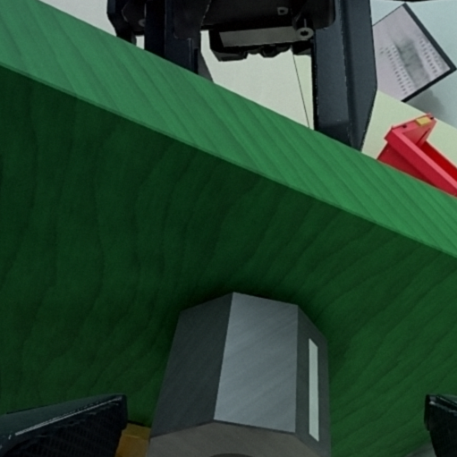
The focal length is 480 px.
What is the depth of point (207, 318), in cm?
8.1
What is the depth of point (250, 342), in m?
0.076
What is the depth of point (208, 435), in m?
0.068
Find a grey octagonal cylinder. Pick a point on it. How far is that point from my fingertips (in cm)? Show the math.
Where the fingertips would meet: pixel (275, 407), depth: about 7.7 cm
Grey octagonal cylinder: pixel (219, 385), depth: about 6.9 cm
Ahead = object depth - fingertip depth = 6.9 - 7.7 = -0.8 cm
Right of the fingertips: about -0.8 cm
Down from the fingertips: about -0.6 cm
Straight-line distance = sqrt(ahead^2 + right^2 + down^2) = sqrt((-0.8)^2 + (-0.8)^2 + (-0.6)^2) = 1.3 cm
